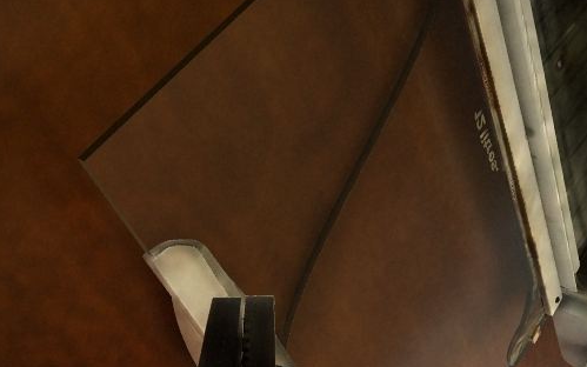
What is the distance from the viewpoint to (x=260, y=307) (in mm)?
179

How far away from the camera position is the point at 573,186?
1.361 ft

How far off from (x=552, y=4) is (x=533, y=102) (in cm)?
4.7

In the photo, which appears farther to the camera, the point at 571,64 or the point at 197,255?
the point at 571,64

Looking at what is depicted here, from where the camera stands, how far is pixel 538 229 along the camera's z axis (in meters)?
0.39

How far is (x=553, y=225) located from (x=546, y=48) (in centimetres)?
9.3

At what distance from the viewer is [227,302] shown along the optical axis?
0.18 metres

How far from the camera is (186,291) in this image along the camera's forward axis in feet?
0.74

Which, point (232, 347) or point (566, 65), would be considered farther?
point (566, 65)

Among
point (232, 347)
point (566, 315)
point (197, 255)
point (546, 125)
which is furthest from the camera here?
point (566, 315)

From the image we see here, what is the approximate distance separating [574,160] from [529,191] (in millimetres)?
51

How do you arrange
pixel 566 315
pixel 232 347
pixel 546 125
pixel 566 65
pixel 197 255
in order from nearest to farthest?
pixel 232 347
pixel 197 255
pixel 546 125
pixel 566 65
pixel 566 315

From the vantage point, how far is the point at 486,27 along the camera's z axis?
12.14 inches

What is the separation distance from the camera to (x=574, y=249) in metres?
0.41

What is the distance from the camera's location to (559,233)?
39.8 centimetres

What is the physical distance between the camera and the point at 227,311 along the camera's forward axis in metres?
0.18

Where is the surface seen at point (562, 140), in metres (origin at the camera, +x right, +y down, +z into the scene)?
(0.135, -0.021, 0.392)

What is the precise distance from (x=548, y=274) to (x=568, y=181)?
50 mm

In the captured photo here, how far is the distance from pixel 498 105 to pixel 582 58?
0.08 m

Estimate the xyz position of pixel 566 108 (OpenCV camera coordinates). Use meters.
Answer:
(0.134, -0.037, 0.385)

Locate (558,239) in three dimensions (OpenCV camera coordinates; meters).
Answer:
(0.136, 0.029, 0.403)

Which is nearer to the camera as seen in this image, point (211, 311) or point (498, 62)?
point (211, 311)

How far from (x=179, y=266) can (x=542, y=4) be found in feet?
0.70
